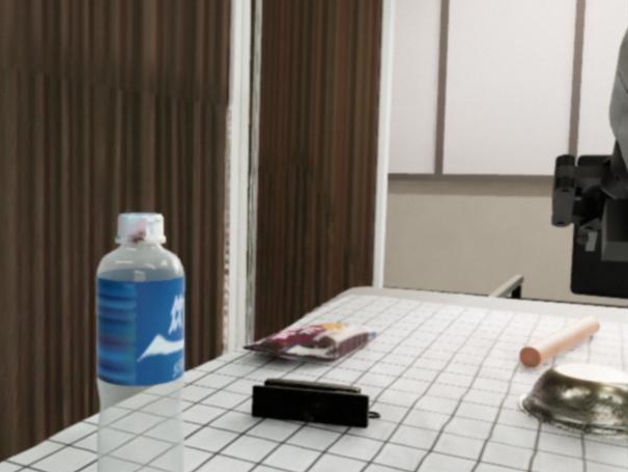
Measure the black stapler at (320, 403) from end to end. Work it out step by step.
Actual span ≈ 10.9 cm
Opposite edges: (251, 396), (368, 408)
Span in pixels = sqrt((368 - 251)^2 + (408 - 396)^2) = 118 px
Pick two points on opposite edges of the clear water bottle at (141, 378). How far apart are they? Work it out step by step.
Actual span ≈ 6.0 cm
Opposite edges: (96, 378), (184, 378)
Span in pixels = 184 - 96 = 88 px
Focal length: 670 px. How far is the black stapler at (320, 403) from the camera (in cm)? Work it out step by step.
Depth = focal length * actual span / span in pixels = 670 * 10.9 / 118 = 61.9 cm
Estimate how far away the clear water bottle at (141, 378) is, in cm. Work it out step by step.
Depth = focal length * actual span / span in pixels = 670 * 6.0 / 88 = 45.7 cm
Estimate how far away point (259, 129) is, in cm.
142.8
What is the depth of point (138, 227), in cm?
44.9
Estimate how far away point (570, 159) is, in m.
0.437
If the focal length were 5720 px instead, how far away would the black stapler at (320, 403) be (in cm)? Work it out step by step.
Depth = focal length * actual span / span in pixels = 5720 * 10.9 / 118 = 528.4 cm
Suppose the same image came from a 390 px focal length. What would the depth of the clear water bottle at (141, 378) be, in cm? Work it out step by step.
Depth = focal length * actual span / span in pixels = 390 * 6.0 / 88 = 26.6 cm
